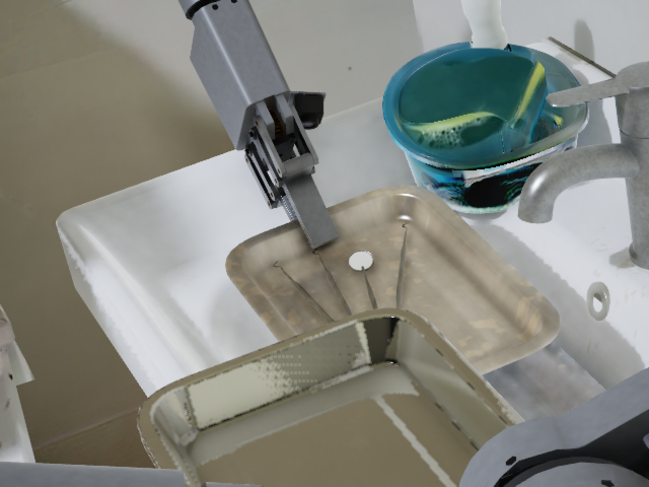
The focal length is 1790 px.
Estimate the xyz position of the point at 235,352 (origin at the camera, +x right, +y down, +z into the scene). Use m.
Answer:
(-0.072, 0.088, 1.446)

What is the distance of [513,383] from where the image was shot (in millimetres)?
1413

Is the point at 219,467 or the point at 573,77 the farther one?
the point at 573,77

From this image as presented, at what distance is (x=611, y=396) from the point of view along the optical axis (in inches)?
23.58

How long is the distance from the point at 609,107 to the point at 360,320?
0.417 meters

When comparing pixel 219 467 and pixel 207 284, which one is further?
pixel 207 284

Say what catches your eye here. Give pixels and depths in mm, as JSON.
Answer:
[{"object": "dental probe", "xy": [399, 280], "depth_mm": 1383}, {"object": "dental mirror", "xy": [360, 258], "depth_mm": 1415}, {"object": "grey tap", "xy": [535, 195], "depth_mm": 1312}]

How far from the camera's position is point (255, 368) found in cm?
118.0

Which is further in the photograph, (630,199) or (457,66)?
(457,66)

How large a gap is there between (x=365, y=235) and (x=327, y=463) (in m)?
0.366

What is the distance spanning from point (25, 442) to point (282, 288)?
29.3 centimetres

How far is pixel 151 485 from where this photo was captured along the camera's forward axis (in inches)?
20.78

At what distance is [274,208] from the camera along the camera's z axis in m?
1.545

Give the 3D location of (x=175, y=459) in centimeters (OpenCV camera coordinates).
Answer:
(-9.2, 13.3, 110.6)

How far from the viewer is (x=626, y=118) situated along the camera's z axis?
51.78 inches

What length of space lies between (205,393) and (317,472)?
106mm

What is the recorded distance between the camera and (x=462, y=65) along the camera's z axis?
151.1 centimetres

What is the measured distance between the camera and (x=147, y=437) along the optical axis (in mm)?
1122
